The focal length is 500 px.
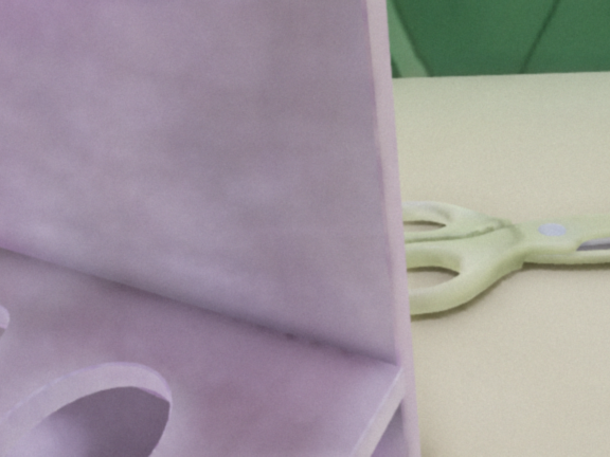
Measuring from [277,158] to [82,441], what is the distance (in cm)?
8.5

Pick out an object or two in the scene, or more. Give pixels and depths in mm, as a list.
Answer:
- green scissors (505,244): 150 mm

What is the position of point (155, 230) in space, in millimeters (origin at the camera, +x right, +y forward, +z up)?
(-26, 86, 0)

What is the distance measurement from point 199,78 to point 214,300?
0.128ft

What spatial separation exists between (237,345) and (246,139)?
1.31 inches

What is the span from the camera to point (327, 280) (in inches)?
2.72

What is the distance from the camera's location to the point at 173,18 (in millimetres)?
62

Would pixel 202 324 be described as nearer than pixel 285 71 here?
No

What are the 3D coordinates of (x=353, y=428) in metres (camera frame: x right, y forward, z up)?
(0.006, 0.061, -0.025)

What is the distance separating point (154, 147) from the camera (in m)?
0.08

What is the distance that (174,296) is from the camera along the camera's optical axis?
9.3 centimetres

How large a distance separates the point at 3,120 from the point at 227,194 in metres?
0.06

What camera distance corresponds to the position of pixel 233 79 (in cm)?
6.1

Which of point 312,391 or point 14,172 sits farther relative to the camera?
point 14,172

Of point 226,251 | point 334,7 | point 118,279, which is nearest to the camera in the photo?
point 334,7

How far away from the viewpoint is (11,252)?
123 mm

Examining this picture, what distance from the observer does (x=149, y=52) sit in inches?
2.63

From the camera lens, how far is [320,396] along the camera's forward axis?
6.7 cm
